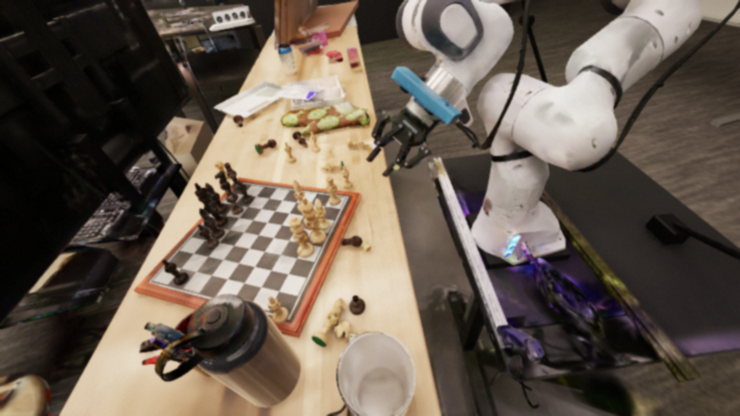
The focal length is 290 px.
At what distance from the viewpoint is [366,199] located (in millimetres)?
763

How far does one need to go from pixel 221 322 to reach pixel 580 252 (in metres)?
0.79

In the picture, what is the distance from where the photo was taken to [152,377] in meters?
0.50

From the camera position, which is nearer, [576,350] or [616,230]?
[576,350]

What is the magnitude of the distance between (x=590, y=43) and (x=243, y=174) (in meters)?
0.87

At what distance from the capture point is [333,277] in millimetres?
604

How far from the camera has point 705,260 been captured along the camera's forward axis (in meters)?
0.71

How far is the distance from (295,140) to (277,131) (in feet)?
0.34

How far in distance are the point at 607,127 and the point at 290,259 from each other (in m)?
0.59

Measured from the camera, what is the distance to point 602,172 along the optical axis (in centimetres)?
95.7

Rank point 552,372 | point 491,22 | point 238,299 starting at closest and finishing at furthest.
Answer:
point 238,299 → point 491,22 → point 552,372

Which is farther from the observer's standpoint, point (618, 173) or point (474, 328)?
point (474, 328)

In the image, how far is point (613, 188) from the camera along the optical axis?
2.964 feet

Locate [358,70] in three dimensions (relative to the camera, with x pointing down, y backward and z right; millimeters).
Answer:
(-654, -1405, -53)

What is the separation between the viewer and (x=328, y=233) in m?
0.67

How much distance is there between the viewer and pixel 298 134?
0.99 meters

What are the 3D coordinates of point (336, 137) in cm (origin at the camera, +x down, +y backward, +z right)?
(-24.0, -99.8, -11.2)

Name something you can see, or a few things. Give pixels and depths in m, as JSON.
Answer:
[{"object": "dark water bottle", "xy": [251, 372], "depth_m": 0.352}, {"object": "white cup", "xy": [366, 360], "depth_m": 0.438}]
